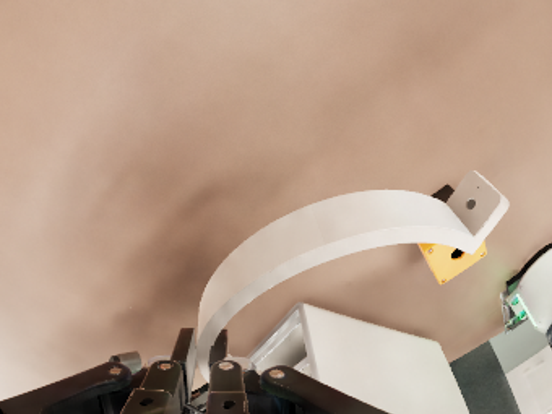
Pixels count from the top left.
The distance from the camera to the spot at (153,385) comes out to 8.6 cm.
The spot at (215,377) sits 9.5 cm from the camera.
The distance from the camera to the white curved bracket at (403,218) comes out to 10.4 cm.
The spot at (327,15) lies at a distance from the spot at (215,377) of about 26.6 cm.
